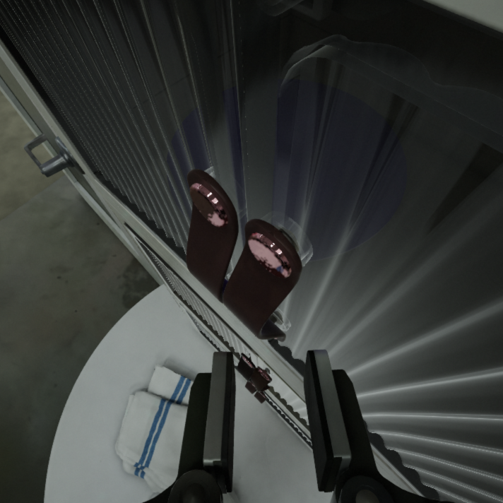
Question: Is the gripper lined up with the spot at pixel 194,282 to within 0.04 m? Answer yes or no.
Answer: no

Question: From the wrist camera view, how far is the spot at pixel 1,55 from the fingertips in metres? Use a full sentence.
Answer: The separation between the fingertips and the spot at pixel 1,55 measures 0.241 m.

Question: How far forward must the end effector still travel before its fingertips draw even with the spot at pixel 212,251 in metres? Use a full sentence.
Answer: Depth-wise, along the approach, the spot at pixel 212,251 lies in front of the fingers by 0.016 m.

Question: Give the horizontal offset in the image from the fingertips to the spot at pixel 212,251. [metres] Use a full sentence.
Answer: Taken left-right from the claw, the spot at pixel 212,251 is located 0.020 m to the left.

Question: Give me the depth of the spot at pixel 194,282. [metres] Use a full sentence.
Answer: Seen from the camera, the spot at pixel 194,282 lies at a depth of 0.255 m.

